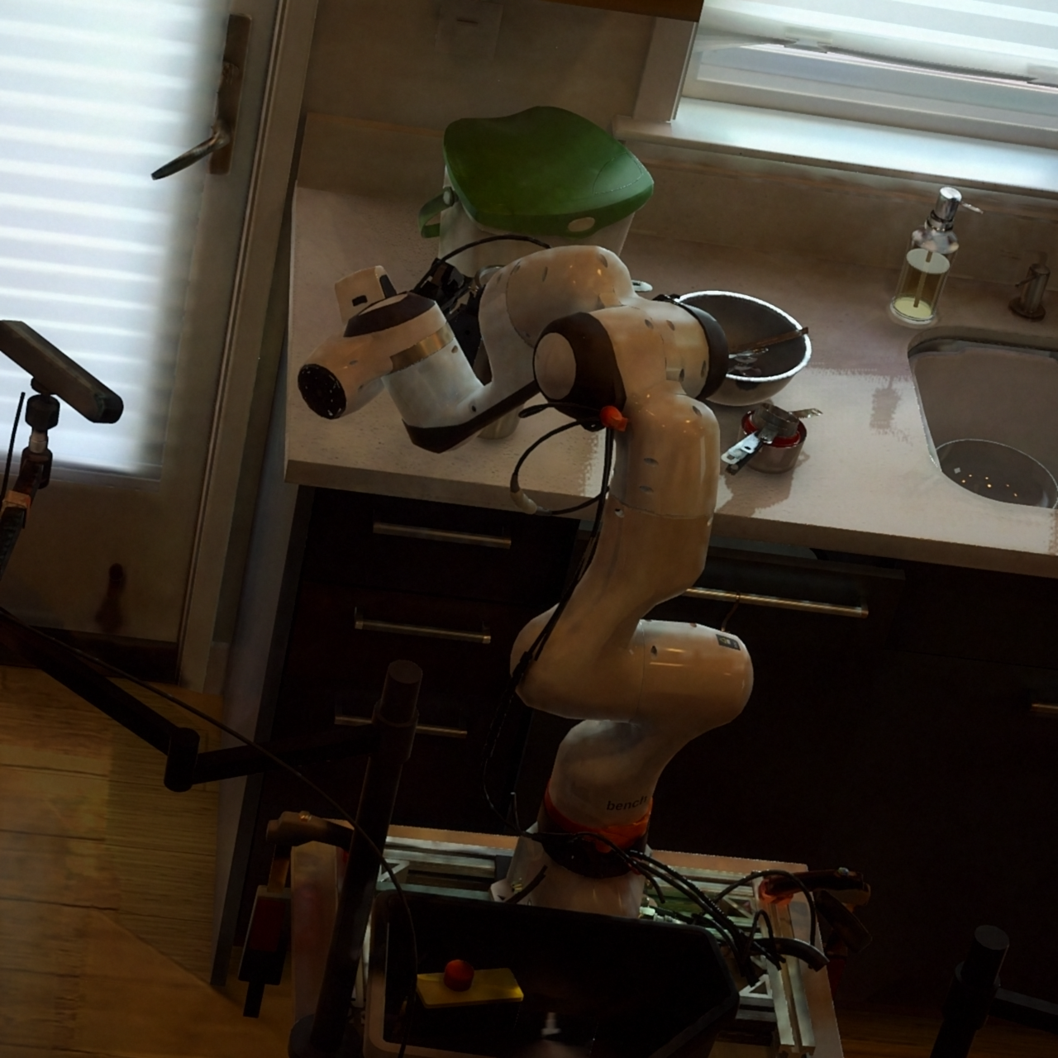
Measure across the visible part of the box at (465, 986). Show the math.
True size ≈ 7.6 cm
Edge pixels: (463, 960), (469, 1034)
Size in pixels = sqrt((469 - 463)^2 + (1034 - 960)^2) = 74 px
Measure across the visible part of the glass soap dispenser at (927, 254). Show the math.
True size ≈ 6.6 cm
Edge pixels: (907, 245), (952, 265)
Size in pixels = sqrt((952 - 907)^2 + (265 - 245)^2) = 49 px
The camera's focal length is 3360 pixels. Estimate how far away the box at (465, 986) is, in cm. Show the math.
Depth = focal length * true size / size in pixels = 3360 * 7.6 / 74 = 345.1 cm
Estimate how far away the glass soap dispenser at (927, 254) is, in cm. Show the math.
Depth = focal length * true size / size in pixels = 3360 * 6.6 / 49 = 452.6 cm
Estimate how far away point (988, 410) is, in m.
4.632
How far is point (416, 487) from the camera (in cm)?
409.4
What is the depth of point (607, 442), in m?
3.384
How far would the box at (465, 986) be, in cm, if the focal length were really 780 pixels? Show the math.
Depth = focal length * true size / size in pixels = 780 * 7.6 / 74 = 80.1 cm
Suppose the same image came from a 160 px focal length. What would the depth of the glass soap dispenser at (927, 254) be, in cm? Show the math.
Depth = focal length * true size / size in pixels = 160 * 6.6 / 49 = 21.6 cm
